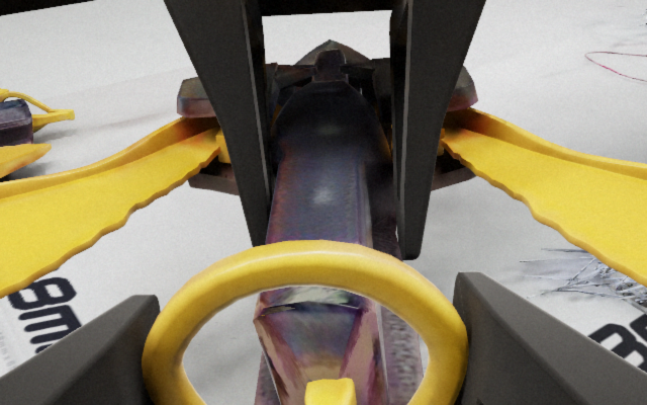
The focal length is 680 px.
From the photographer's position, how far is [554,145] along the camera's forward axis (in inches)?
7.86

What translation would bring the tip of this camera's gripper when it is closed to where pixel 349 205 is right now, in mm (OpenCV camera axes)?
(8, -14, 68)

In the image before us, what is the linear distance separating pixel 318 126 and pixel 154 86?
0.412 metres

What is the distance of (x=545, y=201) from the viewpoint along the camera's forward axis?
176 mm

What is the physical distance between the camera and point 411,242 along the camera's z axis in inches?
6.31

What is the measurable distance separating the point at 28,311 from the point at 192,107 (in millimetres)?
159

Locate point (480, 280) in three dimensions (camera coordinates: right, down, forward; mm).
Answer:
(16, 8, 70)

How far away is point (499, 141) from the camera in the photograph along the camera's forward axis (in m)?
0.212

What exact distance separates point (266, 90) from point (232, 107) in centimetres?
4.3

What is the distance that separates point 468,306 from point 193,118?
168mm

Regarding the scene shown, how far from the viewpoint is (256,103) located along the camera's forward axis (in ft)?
0.503

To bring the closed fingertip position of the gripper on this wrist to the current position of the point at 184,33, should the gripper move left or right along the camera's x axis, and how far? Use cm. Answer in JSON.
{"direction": "left", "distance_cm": 2.8}

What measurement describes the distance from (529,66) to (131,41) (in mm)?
394

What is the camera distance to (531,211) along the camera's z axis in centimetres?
17.4

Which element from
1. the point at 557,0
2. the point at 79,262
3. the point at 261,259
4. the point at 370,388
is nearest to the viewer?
the point at 261,259

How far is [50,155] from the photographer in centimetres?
45.7

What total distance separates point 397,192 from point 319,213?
0.033 metres

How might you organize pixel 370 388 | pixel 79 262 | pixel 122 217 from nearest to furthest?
pixel 370 388, pixel 122 217, pixel 79 262

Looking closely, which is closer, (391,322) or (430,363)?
(430,363)

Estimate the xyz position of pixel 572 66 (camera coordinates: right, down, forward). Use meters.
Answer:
(0.215, -0.117, 0.585)

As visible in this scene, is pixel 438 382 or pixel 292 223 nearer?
pixel 438 382

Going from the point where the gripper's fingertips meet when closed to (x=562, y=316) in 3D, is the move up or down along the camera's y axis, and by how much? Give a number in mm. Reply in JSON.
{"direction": "down", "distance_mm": 35}

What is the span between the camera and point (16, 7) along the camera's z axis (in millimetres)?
1781

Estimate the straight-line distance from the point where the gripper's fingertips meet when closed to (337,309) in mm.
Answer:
35

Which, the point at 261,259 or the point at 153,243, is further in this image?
the point at 153,243

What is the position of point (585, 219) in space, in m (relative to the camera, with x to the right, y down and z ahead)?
(0.065, 0.004, 0.168)

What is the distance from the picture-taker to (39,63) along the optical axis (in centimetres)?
64.0
